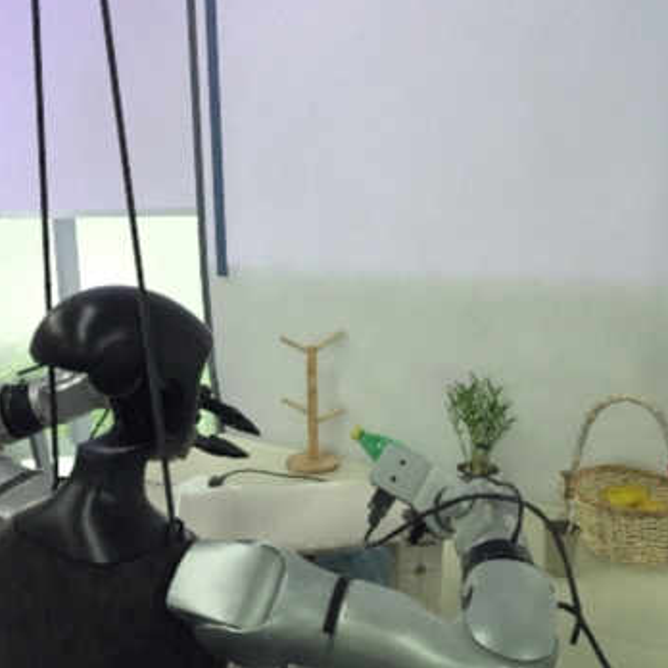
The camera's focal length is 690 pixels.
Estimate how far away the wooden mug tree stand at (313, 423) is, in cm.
144.8
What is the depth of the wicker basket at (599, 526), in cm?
104.5
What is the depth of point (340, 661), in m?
0.469
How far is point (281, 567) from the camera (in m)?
0.510
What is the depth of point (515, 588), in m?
0.505
